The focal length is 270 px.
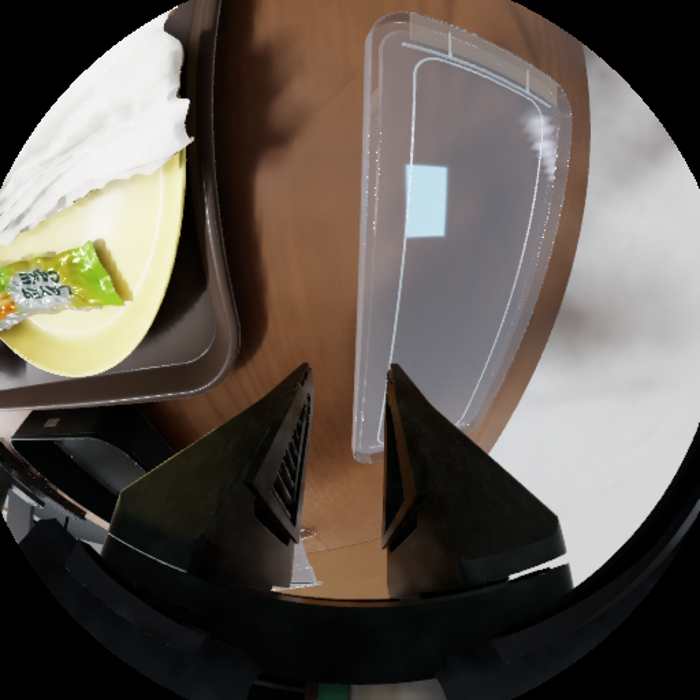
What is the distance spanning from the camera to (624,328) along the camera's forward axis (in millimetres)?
126

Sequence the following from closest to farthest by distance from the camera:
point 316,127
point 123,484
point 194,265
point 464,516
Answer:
point 464,516
point 316,127
point 194,265
point 123,484

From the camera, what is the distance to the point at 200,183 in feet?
0.25

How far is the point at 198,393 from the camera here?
0.13m

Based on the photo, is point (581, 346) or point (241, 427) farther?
point (581, 346)

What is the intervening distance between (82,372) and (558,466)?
415mm

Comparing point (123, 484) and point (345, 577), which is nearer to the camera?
point (123, 484)

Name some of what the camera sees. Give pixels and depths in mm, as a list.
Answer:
- clear plastic lid (484,167): 107 mm
- green snack wrapper (78,291): 81 mm
- white napkin (160,126): 41 mm

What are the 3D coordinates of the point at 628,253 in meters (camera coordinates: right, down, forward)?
(0.204, -0.071, 0.107)

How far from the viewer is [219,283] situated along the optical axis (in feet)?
0.33

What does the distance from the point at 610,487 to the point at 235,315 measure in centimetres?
32.7

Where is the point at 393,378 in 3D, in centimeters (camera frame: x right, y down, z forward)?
(1.3, 0.9, 8.1)

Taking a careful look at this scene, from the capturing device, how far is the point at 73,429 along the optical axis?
0.10 meters

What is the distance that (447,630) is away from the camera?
16 millimetres

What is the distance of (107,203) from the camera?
0.230 ft

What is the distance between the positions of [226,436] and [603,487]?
11.98 inches

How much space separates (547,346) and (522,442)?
0.438 ft

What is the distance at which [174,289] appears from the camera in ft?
0.36
